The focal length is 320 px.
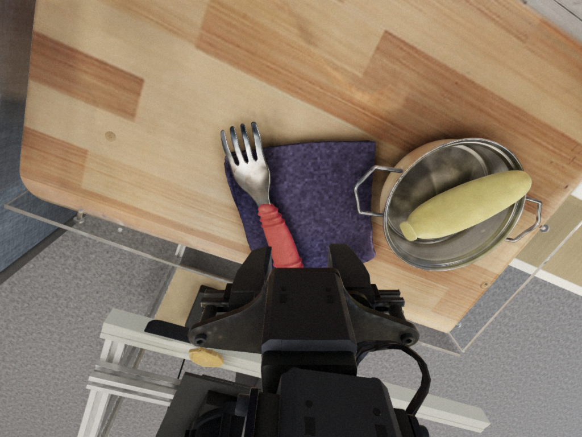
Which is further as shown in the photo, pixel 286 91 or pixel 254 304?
pixel 286 91

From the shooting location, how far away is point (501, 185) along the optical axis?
0.681 ft

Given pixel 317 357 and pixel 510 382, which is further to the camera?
pixel 510 382

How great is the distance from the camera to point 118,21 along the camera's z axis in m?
0.189

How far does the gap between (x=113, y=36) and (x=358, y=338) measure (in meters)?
0.220

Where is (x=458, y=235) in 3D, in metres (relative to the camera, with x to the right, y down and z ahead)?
(0.140, 0.014, 0.264)

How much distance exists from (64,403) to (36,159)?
1.410 metres

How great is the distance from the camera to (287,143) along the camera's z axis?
8.91 inches

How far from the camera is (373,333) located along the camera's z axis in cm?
14.0

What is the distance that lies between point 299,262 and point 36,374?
4.510 feet

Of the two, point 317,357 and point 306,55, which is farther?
point 306,55

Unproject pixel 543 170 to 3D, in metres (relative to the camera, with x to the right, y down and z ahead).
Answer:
(0.197, -0.037, 0.247)

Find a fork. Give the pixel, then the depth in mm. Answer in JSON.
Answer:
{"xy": [284, 248], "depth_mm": 242}

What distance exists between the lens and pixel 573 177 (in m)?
0.251

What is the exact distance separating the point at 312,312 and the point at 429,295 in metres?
0.231

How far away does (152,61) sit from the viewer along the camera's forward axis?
199 millimetres

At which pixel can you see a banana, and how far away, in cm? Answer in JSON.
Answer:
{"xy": [466, 210], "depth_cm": 22.0}

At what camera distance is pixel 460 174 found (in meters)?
0.242

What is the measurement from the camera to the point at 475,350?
121.2 centimetres
